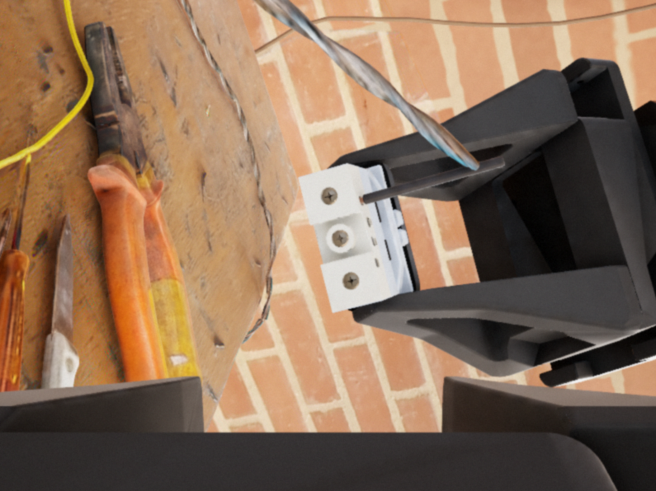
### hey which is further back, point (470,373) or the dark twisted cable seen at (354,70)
Point (470,373)

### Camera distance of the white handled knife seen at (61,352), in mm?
Roughly 390 mm

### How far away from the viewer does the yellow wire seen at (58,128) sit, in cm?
Roughly 43.9 cm

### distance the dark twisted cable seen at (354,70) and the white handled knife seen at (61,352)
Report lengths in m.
Roughly 0.240 m

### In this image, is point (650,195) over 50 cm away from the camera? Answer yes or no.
No

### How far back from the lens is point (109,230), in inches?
Roughly 17.9 in

